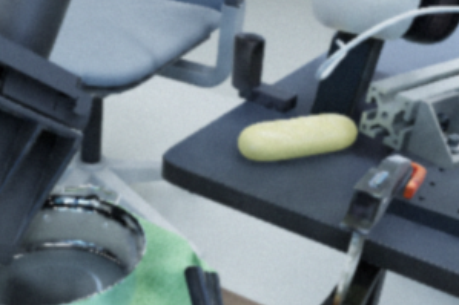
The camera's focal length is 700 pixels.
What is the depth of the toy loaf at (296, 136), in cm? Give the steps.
Real span ≈ 2.9 cm
Endpoints: (294, 118), (300, 156)
Span in the image = sqrt((300 - 294)^2 + (156 - 118)^2) = 38 px
Depth = focal length * real span / span in the image = 700 * 2.9 / 38 = 53.4 cm
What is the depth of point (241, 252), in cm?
168.0
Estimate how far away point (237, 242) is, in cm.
171.2
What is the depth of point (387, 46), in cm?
75.5
